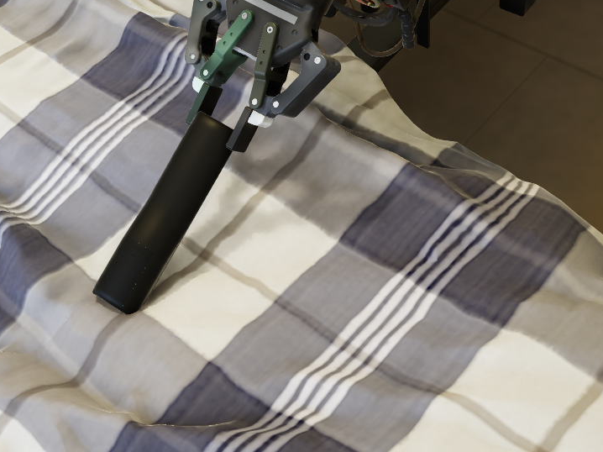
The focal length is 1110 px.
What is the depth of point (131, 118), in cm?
103.0
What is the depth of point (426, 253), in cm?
90.3
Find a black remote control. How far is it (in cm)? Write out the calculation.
Location: (196, 177)
Opposite edges: (112, 306), (220, 121)
Apparent size = sqrt((220 - 112)^2 + (306 - 121)^2) = 214 px
Physical size: about 16.9 cm
Distance = focal length * physical size / apparent size = 1110 * 16.9 / 214 = 87.7 cm
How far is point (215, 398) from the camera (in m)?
0.832
